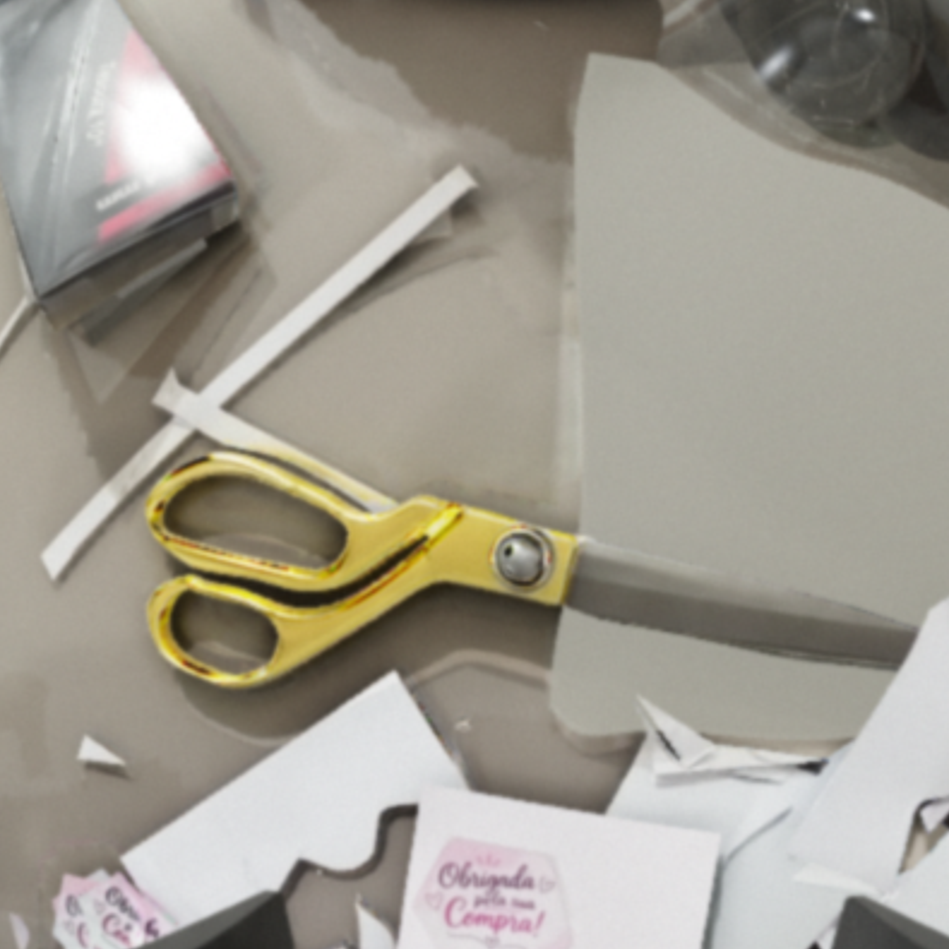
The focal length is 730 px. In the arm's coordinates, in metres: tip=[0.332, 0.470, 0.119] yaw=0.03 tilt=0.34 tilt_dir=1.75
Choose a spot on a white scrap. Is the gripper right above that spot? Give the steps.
White scrap: pixel (318, 825)
Where the gripper would land: (579, 805)
Error right in the image ≈ -0.079 m
Error up in the image ≈ -0.012 m
Image right, in the arm's axes = (cos(yaw), sin(yaw)) = (cos(0.03), sin(0.03)) = (1.000, 0.030)
Image up, in the arm's axes = (-sin(yaw), cos(yaw)) = (-0.030, 1.000)
Move = error right × image right + error up × image up = -0.079 × (1.000, 0.030) + (-0.012) × (-0.030, 1.000) = (-0.079, -0.014) m
New position = tip + move = (0.332, 0.470) + (-0.079, -0.014) = (0.253, 0.456) m
Distance to move = √((-0.079)² + (-0.014)²) = 0.080 m
Lined up (within 0.02 m)? 0.080 ≥ 0.02, so no
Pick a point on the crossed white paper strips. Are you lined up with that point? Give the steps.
Crossed white paper strips: pixel (203, 409)
Where the gripper would land: (579, 805)
Error right in the image ≈ -0.130 m
Error up in the image ≈ 0.120 m
Image right, in the arm's axes = (cos(yaw), sin(yaw)) = (cos(0.03), sin(0.03)) = (1.000, 0.030)
Image up, in the arm's axes = (-sin(yaw), cos(yaw)) = (-0.030, 1.000)
Move = error right × image right + error up × image up = -0.130 × (1.000, 0.030) + 0.120 × (-0.030, 1.000) = (-0.134, 0.116) m
New position = tip + move = (0.332, 0.470) + (-0.134, 0.116) = (0.198, 0.586) m
Distance to move = √((-0.134)² + 0.116²) = 0.177 m
Lined up (within 0.02 m)? 0.177 ≥ 0.02, so no
